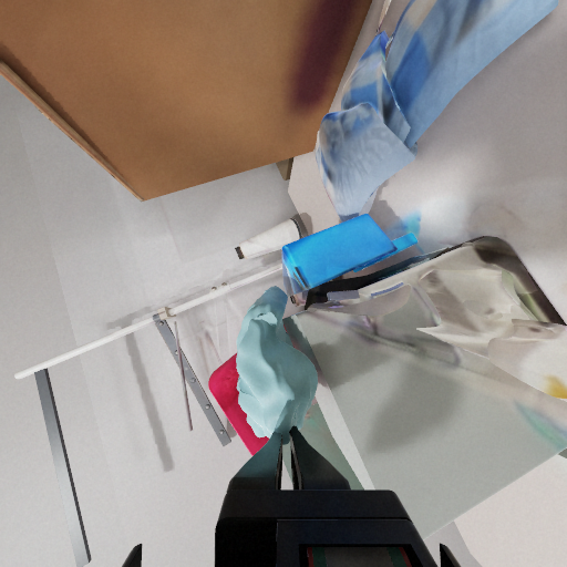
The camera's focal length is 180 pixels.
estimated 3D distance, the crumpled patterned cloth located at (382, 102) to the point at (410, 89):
2.1 cm
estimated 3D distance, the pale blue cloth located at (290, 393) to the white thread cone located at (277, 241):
40.4 cm
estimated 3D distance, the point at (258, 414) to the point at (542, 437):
28.3 cm
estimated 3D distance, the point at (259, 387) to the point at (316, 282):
12.0 cm
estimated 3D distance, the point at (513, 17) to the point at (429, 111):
5.0 cm
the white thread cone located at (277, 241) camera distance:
49.0 cm
